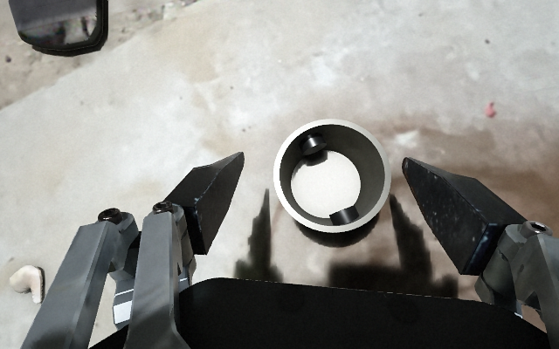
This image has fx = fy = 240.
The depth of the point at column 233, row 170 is 11.2cm.
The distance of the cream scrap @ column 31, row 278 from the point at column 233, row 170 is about 19.2cm.
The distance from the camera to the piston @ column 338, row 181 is 16.5cm.
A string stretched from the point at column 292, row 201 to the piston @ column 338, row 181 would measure 3.5cm.
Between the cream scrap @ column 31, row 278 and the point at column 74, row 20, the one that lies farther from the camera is the point at column 74, row 20.
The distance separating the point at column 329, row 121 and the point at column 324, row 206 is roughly 5.8cm.
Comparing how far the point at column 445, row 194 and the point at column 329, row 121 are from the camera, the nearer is the point at column 445, row 194.
